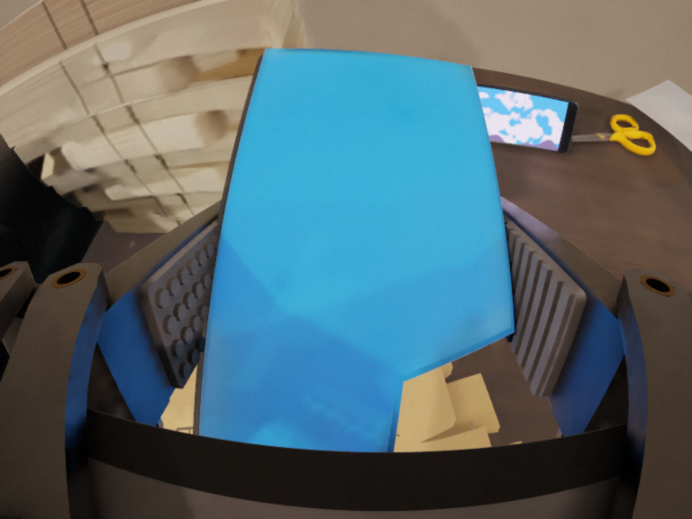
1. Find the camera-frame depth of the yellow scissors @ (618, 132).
41.5 centimetres, roughly.
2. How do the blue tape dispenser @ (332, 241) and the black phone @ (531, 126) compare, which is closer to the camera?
The blue tape dispenser.
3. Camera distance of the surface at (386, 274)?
It's about 7.0 centimetres away.
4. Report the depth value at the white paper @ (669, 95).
41.8 centimetres from the camera.
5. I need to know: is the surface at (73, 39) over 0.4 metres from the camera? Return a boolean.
False
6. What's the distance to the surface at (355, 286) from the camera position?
Its depth is about 6.9 centimetres.
